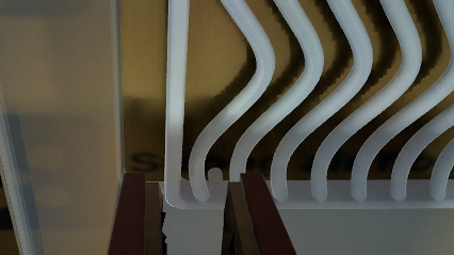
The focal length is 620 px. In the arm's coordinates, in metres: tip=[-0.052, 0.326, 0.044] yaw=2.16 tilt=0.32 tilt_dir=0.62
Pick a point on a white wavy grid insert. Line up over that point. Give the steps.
White wavy grid insert: pixel (351, 191)
Where the gripper would land: (182, 94)
Error right in the image ≈ 0.043 m
Error up in the image ≈ -0.033 m
Image right, in the arm's axes = (cos(yaw), sin(yaw)) = (cos(2.16), sin(2.16)) = (-0.556, 0.831)
Image up, in the arm's axes = (-sin(yaw), cos(yaw)) = (-0.831, -0.556)
Move = error right * image right + error up * image up = 0.043 * (-0.556, 0.831) + (-0.033) * (-0.831, -0.556) = (0.004, 0.054) m
Target = tip + move = (-0.052, 0.326) + (0.004, 0.054) = (-0.048, 0.380) m
Length of the move = sqrt(0.004^2 + 0.054^2) = 0.054 m
Lined up already (within 0.02 m)? 0.054 >= 0.02, so no
